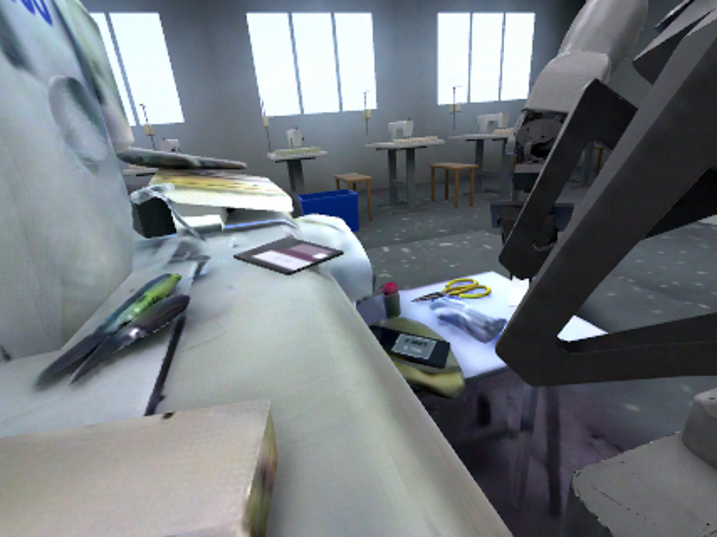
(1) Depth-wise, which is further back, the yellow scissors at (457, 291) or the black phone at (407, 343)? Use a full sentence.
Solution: For the yellow scissors at (457, 291) versus the black phone at (407, 343), the deeper object is the yellow scissors.
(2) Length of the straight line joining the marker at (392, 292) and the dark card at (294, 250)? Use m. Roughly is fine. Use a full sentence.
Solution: The marker at (392, 292) and the dark card at (294, 250) are 0.49 m apart.
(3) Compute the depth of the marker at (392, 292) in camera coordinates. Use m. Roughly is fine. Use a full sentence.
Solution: The marker at (392, 292) lies at roughly 0.81 m from the camera.
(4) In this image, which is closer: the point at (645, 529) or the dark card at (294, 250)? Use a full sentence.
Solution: Weighing the point at (645, 529) against the dark card at (294, 250) for camera distance, the nearer is the dark card at (294, 250).
